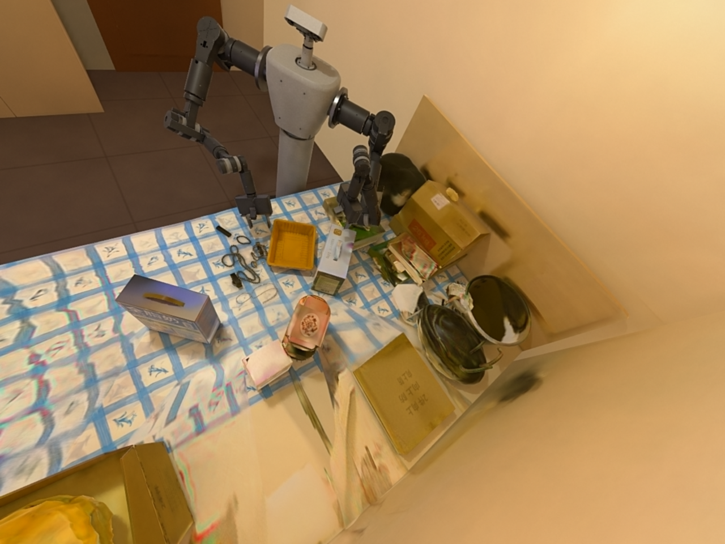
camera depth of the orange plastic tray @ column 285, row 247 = 140 centimeters
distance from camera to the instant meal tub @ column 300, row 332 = 97 centimeters
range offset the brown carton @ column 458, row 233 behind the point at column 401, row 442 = 27 centimeters
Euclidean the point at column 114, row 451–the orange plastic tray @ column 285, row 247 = 97 centimeters
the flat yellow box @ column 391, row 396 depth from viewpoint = 113 centimeters
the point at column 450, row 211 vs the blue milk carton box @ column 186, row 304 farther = the point at column 450, row 211
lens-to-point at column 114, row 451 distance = 61 centimeters
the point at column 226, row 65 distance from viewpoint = 127 centimeters
